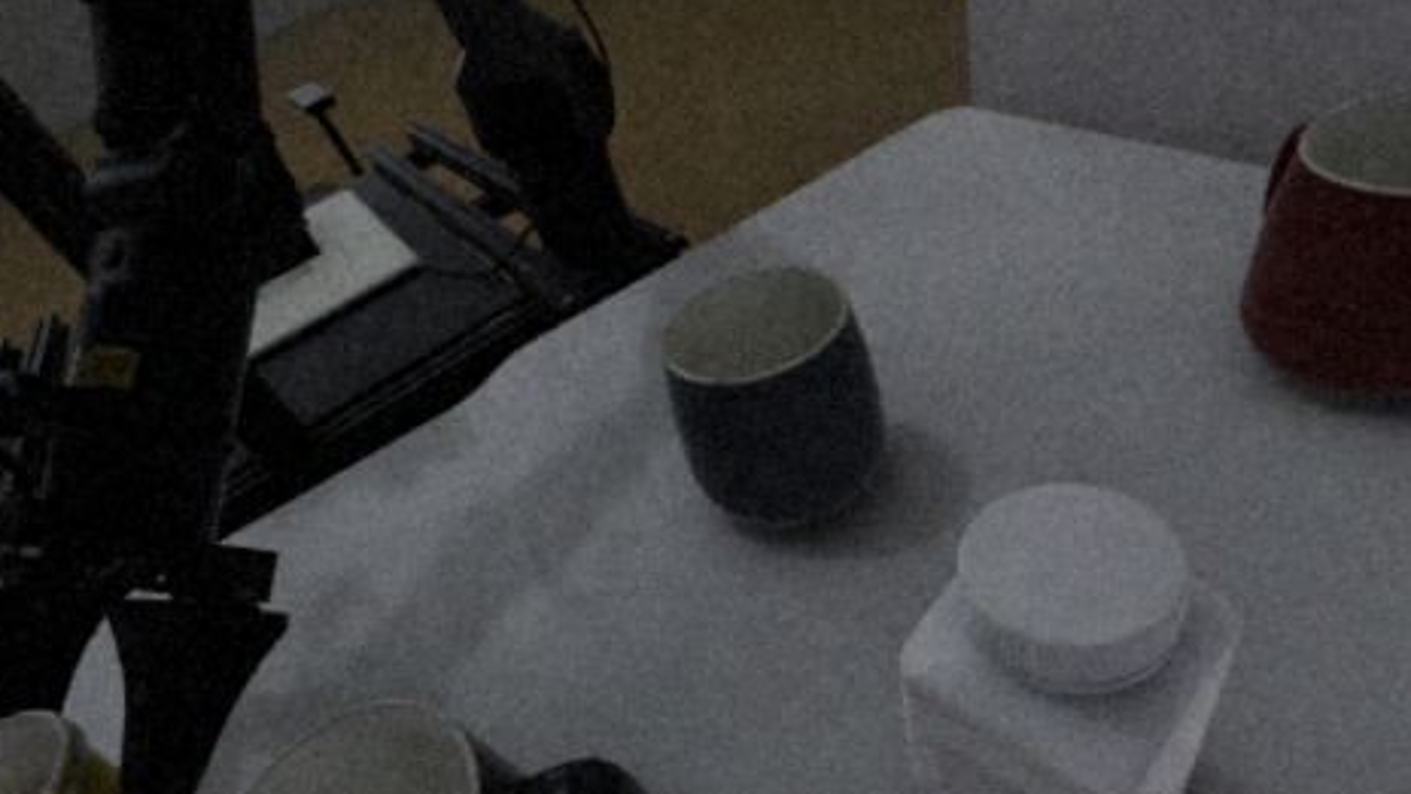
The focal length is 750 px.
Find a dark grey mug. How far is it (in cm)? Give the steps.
Location: (789, 348)
Edges: (744, 274), (805, 521)
Size in pixels = √((805 - 744)² + (521 - 274)²) = 254 px
True size ≈ 11.3 cm
Distance from the camera = focal length × true size / size in pixels = 750 × 11.3 / 254 = 33.4 cm
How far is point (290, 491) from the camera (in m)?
0.666
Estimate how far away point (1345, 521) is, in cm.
26.7
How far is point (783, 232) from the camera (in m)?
0.531
